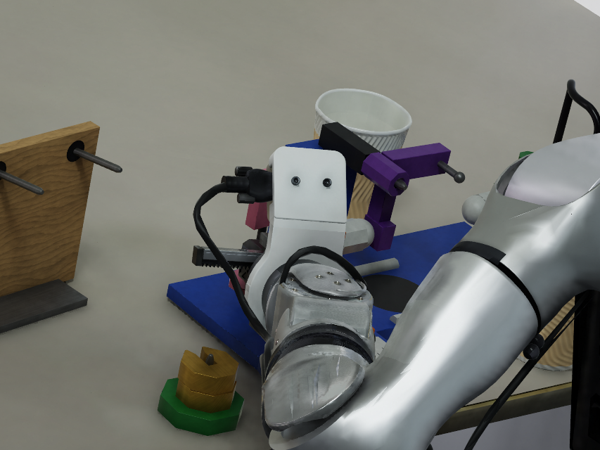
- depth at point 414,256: 2.03 meters
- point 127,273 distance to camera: 1.95 meters
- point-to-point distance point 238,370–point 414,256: 0.22 meters
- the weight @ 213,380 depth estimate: 1.77 meters
